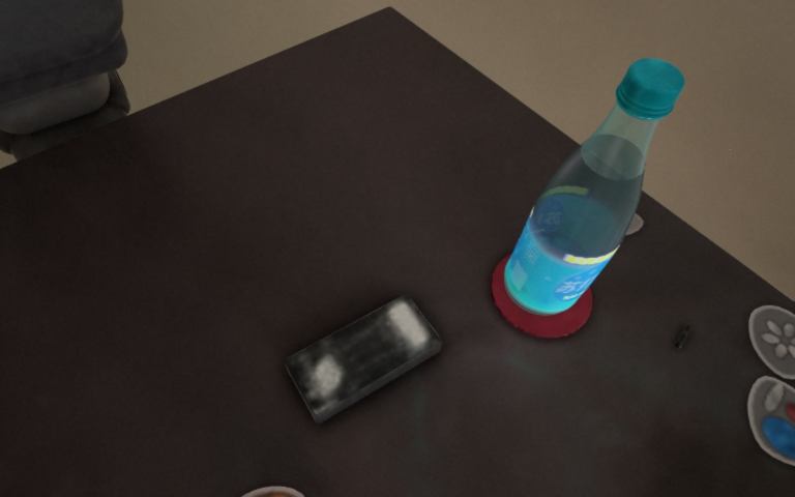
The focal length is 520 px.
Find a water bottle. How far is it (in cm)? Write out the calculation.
Position in the image: (560, 234)
Endpoints: (543, 189), (627, 231)
Span in the image = √((627 - 543)² + (231 - 189)²) = 94 px
Real span ≈ 6.2 cm
Distance = focal length × real span / span in the image = 520 × 6.2 / 94 = 34.3 cm
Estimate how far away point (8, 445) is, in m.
0.38
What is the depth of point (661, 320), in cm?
46.0
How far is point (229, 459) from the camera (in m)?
0.38
